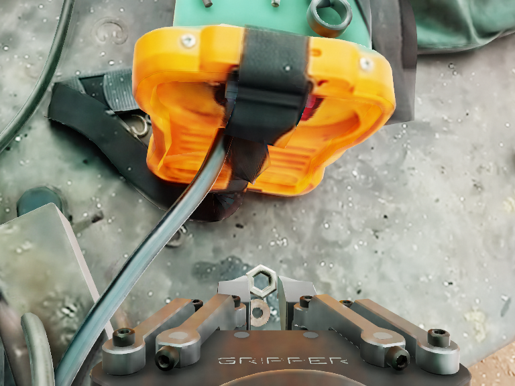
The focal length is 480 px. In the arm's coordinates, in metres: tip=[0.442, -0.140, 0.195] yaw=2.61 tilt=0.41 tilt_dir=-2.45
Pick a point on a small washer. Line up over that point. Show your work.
Small washer: pixel (260, 323)
Where the gripper would land: (217, 304)
Error right in the picture ≈ 0.038 m
Error up in the picture ≈ -0.016 m
Picture right, in the arm's axes = (cos(yaw), sin(yaw)) = (cos(2.61), sin(2.61)) = (-0.862, 0.507)
Picture up, in the arm's axes = (-sin(yaw), cos(yaw)) = (-0.507, -0.862)
Move = error right * picture right + error up * picture up = 0.038 * (-0.862, 0.507) + (-0.016) * (-0.507, -0.862) = (-0.025, 0.033) m
New position = tip + move = (0.442, -0.140) + (-0.025, 0.033) = (0.417, -0.107) m
Length of the move = sqrt((-0.025)^2 + 0.033^2) = 0.041 m
Lined up before the move (within 0.02 m)? 0.041 >= 0.02, so no
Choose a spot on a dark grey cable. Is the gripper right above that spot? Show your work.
Dark grey cable: pixel (11, 134)
Where the gripper would land: (217, 304)
Error right in the picture ≈ -0.173 m
Error up in the picture ≈ 0.129 m
Picture right, in the arm's axes = (cos(yaw), sin(yaw)) = (cos(2.61), sin(2.61)) = (-0.862, 0.507)
Picture up, in the arm's axes = (-sin(yaw), cos(yaw)) = (-0.507, -0.862)
Move = error right * picture right + error up * picture up = -0.173 * (-0.862, 0.507) + 0.129 * (-0.507, -0.862) = (0.084, -0.199) m
New position = tip + move = (0.442, -0.140) + (0.084, -0.199) = (0.526, -0.339) m
Length of the move = sqrt(0.084^2 + (-0.199)^2) = 0.216 m
Lined up (within 0.02 m)? 0.216 >= 0.02, so no
